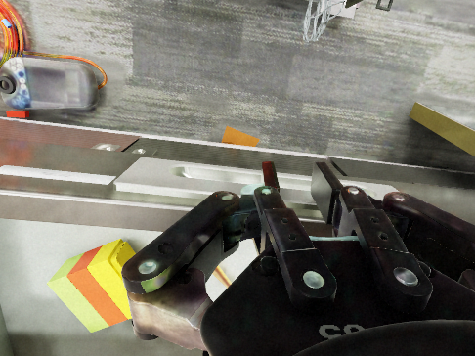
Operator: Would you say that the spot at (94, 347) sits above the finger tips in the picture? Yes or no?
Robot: No.
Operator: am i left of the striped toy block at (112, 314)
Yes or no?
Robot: no
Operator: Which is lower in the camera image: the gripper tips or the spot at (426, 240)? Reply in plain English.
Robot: The spot at (426, 240) is lower in the camera image.
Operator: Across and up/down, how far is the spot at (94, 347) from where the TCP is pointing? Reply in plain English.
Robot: Roughly 0.196m left and 0.227m down.
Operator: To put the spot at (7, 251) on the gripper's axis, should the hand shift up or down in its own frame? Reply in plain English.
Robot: You'd move down.
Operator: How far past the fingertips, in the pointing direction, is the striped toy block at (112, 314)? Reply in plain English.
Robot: 0.017m in the pointing direction.
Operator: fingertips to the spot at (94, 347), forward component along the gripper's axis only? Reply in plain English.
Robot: Approx. 0.042m.
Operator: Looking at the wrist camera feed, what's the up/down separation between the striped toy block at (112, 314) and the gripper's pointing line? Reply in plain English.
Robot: A correction of 0.142m down.
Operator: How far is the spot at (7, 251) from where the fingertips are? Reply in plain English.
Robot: 0.269m away.
